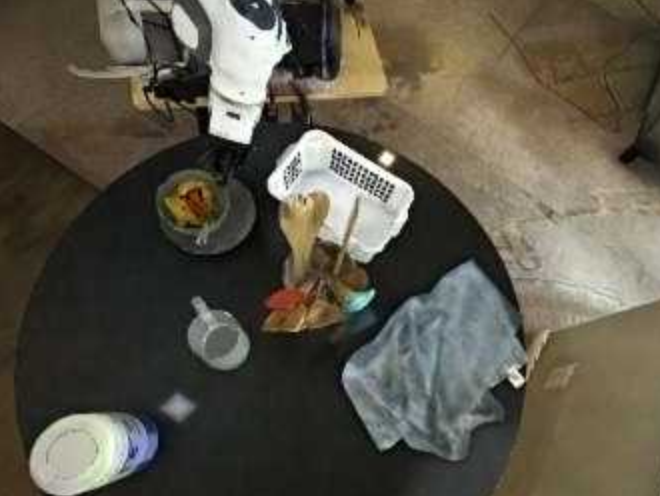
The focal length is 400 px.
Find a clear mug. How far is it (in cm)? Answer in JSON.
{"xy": [223, 333], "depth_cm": 82.0}
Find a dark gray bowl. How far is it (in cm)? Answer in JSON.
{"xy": [221, 205], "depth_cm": 86.5}
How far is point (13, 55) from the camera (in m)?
1.771
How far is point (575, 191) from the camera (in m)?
2.113
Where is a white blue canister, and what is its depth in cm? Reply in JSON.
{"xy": [55, 459], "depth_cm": 55.2}
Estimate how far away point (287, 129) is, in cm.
102.6
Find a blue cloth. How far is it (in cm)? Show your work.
Location: (411, 385)
Edges: (372, 438), (511, 305)
Size in the image = √((511 - 372)² + (438 - 305)²) = 192 px
Actual size ≈ 45.2 cm
Distance from the camera = focal length × actual size / size in the image = 400 × 45.2 / 192 = 94.2 cm
